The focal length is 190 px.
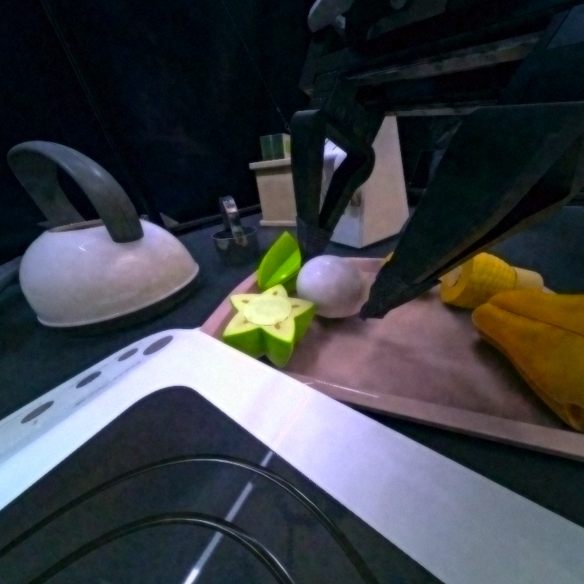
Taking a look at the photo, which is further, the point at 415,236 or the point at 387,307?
the point at 387,307

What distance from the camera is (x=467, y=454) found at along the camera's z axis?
0.07 meters

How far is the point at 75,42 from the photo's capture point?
0.26 m

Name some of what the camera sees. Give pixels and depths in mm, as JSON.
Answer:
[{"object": "star fruit", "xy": [256, 323], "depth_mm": 92}, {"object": "white kettle", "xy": [93, 294], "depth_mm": 136}]

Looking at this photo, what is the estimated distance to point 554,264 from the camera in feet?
0.57

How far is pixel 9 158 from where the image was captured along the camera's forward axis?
0.14 meters

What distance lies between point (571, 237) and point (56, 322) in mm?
512

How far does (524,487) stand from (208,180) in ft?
1.88

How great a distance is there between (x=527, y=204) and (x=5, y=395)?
0.26 metres

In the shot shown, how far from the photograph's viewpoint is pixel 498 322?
87 millimetres

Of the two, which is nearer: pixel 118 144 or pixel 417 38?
pixel 417 38

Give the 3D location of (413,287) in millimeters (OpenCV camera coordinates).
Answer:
(47, -2, 73)

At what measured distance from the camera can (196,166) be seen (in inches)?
16.77

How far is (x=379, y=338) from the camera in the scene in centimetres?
11.6

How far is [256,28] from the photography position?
18.16 inches

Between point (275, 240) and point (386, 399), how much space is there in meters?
0.28

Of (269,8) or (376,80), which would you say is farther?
(269,8)

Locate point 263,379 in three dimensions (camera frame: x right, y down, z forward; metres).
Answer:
(-0.010, 0.030, 0.065)
